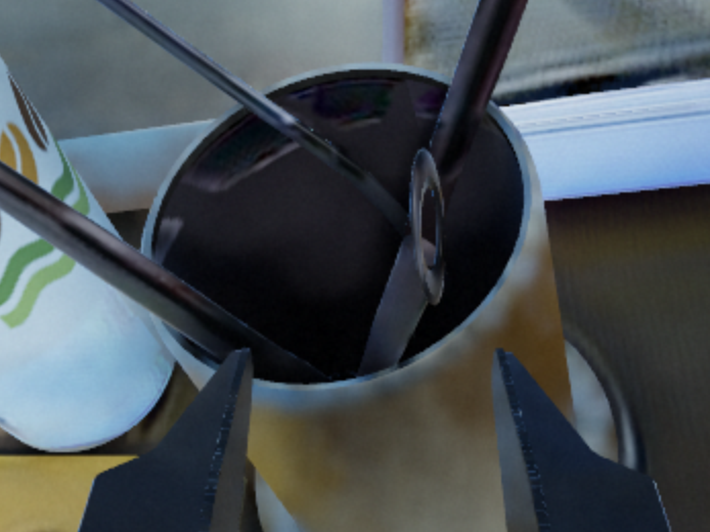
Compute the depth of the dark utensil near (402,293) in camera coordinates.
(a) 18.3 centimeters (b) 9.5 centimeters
(a)
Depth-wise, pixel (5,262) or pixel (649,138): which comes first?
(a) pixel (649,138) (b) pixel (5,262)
(b)
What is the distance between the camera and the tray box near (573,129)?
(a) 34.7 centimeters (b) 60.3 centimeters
(a)
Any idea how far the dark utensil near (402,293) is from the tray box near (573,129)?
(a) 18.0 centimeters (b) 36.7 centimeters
(a)
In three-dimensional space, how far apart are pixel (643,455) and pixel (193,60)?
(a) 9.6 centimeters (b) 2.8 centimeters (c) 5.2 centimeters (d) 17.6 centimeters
(d)
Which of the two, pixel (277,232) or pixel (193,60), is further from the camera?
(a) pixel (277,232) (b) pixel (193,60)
(a)
